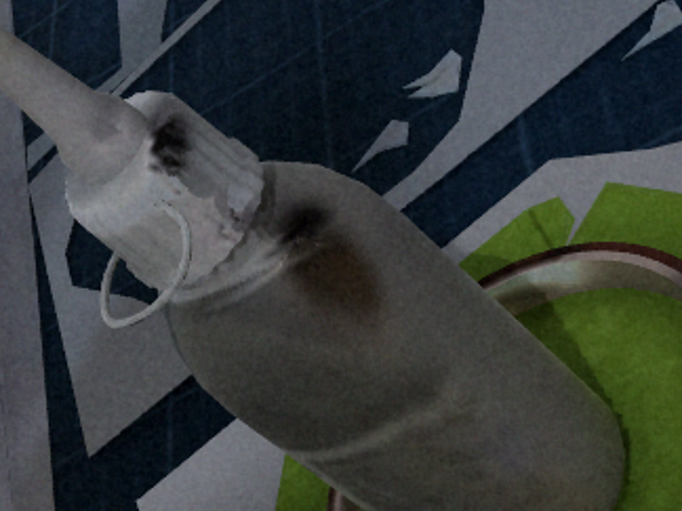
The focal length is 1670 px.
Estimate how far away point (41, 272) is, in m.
0.47
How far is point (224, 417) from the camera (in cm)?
38.2
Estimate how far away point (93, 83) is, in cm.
50.6
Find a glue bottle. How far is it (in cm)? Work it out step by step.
Position in the image: (379, 381)
Endpoints: (329, 485), (477, 281)
Size in the image = √((477 − 329)² + (485 − 281)²) = 252 px
True size ≈ 4.1 cm
Depth = focal length × true size / size in the image = 1670 × 4.1 / 252 = 27.2 cm
